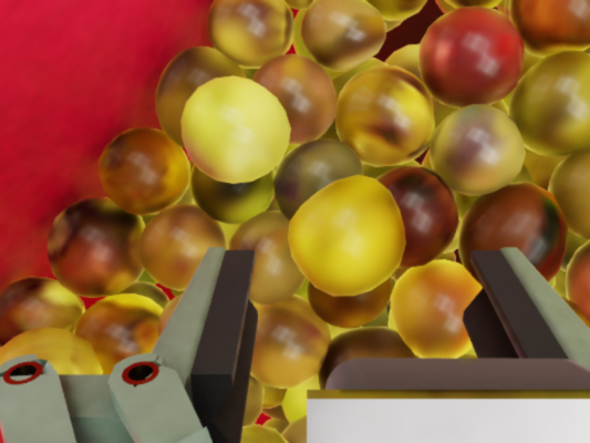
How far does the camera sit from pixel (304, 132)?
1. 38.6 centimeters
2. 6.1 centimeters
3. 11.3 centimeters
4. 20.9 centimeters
4.
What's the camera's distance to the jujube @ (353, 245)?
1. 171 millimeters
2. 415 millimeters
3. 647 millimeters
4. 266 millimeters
1.
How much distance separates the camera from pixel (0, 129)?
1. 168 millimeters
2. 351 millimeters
1.
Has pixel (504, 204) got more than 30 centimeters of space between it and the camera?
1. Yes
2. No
2.
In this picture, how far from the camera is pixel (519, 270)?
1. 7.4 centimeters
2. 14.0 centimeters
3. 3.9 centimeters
2.
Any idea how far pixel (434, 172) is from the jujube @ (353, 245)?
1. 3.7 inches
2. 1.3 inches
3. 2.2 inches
3.
